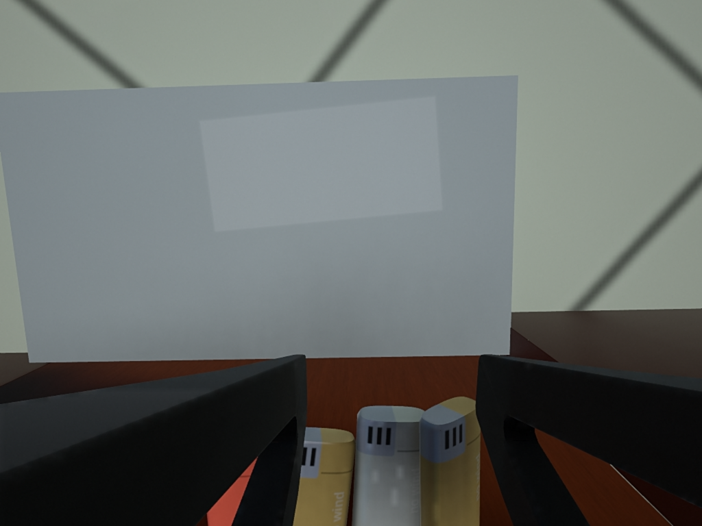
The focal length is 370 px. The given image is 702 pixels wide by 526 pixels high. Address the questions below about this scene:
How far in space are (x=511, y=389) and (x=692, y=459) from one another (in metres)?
0.03

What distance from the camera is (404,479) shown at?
0.411 ft

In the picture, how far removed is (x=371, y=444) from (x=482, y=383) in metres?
0.06

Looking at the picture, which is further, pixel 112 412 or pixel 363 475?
pixel 363 475

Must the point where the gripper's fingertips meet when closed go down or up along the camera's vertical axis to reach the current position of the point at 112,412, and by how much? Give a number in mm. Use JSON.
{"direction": "up", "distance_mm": 17}

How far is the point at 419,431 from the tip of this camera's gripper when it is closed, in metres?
0.05

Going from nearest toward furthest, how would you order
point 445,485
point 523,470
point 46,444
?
point 46,444 < point 523,470 < point 445,485

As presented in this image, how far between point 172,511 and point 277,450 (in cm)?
4.4

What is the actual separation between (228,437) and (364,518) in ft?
0.39

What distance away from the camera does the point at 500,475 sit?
0.226 feet

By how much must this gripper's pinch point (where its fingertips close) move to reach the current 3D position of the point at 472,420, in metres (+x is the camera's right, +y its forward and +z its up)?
(0.031, 0.039, -0.025)

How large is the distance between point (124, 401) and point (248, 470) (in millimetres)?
117

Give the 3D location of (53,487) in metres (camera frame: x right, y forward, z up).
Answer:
(-0.012, 0.016, -0.009)

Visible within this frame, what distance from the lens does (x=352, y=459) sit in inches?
5.02

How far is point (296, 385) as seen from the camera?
6.6 centimetres

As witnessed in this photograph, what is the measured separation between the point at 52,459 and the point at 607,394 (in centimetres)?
5.0

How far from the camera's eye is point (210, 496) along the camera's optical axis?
0.03m

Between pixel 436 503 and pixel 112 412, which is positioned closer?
pixel 112 412

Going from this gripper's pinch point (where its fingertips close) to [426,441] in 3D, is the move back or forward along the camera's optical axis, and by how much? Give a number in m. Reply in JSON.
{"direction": "forward", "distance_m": 0.034}

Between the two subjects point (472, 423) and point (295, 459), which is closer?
point (295, 459)

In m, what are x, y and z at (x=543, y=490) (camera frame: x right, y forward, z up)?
(0.031, 0.060, -0.037)

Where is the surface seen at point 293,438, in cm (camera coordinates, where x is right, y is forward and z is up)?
(-1.0, 6.7, -3.2)

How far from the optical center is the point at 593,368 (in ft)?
0.17

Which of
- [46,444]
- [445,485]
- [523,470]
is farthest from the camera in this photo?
[445,485]

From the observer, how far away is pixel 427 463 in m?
0.12

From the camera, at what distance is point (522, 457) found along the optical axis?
2.55 inches

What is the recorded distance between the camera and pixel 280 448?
6.6cm
